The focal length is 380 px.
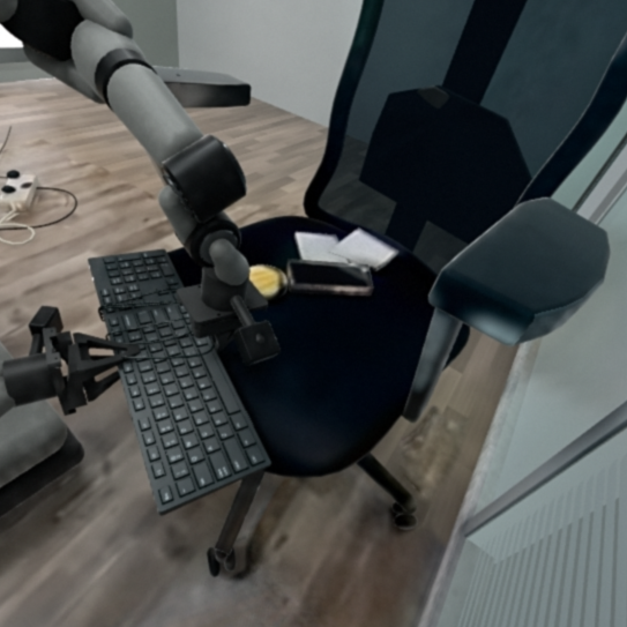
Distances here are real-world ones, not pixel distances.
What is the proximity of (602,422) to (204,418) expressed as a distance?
55.4 cm

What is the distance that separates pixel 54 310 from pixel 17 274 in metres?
0.936

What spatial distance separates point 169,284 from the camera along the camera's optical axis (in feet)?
2.014

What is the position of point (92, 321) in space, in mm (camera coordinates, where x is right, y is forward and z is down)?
(-666, 1126, 25)

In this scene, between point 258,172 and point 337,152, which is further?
point 258,172

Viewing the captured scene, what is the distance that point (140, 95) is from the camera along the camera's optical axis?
0.369 meters

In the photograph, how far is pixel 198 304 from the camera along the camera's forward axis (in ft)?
1.526

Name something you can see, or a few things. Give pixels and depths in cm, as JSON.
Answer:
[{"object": "white notebook", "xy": [329, 244], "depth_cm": 81.0}, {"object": "white power strip", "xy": [15, 192], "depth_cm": 144.7}, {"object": "black keyboard", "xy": [218, 453], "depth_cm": 42.5}, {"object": "black phone", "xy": [342, 276], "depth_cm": 71.9}]

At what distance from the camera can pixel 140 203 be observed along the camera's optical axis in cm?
164.9

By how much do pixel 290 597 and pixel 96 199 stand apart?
162.7 centimetres

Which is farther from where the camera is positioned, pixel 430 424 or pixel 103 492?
pixel 430 424

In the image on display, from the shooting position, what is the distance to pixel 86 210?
1535mm

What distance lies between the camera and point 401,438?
104.2 cm

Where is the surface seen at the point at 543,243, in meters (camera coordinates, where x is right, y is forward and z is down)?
(0.192, 0.331, -0.059)

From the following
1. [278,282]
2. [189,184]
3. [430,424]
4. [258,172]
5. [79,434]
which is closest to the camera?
[189,184]

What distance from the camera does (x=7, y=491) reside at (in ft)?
2.155

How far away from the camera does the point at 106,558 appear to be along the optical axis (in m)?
0.712

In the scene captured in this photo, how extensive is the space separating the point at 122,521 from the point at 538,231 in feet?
2.881
